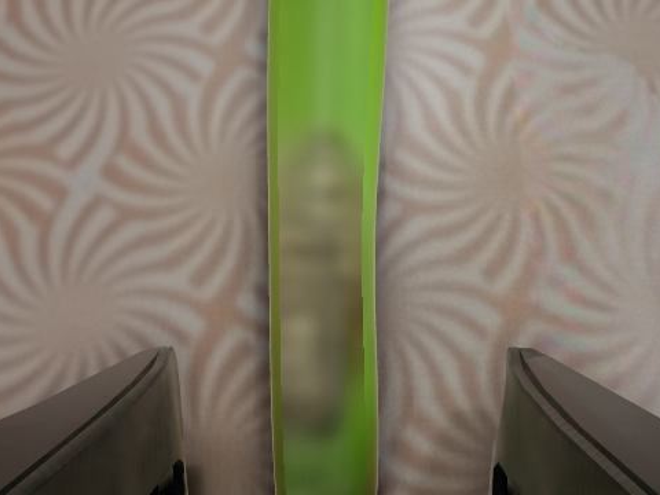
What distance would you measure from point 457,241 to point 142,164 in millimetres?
40

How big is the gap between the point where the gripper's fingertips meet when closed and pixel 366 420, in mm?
5

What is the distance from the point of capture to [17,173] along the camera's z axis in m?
0.13

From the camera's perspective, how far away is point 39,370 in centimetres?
12.0

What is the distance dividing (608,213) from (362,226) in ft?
0.10

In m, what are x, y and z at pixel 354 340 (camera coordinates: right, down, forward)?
(0.003, 0.010, 0.109)

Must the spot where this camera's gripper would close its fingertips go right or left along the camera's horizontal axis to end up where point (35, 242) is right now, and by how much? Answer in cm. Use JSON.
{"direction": "left", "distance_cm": 3.6}

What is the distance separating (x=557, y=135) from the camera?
12.7 cm

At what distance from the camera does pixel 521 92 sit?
13.0cm

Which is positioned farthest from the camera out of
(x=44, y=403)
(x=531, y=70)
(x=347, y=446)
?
(x=531, y=70)

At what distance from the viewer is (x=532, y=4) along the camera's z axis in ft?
0.44

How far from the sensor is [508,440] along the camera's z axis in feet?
0.30

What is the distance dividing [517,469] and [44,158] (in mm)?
73

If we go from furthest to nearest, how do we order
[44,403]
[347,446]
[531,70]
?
[531,70] > [347,446] > [44,403]

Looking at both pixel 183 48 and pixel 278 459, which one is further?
pixel 183 48

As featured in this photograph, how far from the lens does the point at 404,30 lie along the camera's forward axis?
133 millimetres

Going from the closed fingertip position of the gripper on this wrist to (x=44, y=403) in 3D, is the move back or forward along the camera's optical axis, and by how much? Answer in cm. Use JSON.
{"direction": "back", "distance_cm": 2.4}

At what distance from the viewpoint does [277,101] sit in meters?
0.12

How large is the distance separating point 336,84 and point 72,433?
0.195 feet

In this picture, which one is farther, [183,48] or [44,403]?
[183,48]

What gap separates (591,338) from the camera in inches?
4.67

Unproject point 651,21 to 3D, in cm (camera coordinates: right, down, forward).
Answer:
(4.1, -2.9, 13.2)

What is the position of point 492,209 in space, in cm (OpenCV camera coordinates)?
(2.0, -0.5, 12.4)

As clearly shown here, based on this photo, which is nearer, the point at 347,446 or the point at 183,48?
the point at 347,446

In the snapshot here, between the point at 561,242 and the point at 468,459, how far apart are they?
2.8 cm

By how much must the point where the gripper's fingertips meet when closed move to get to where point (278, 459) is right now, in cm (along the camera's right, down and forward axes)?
(-0.6, 0.6, 0.3)
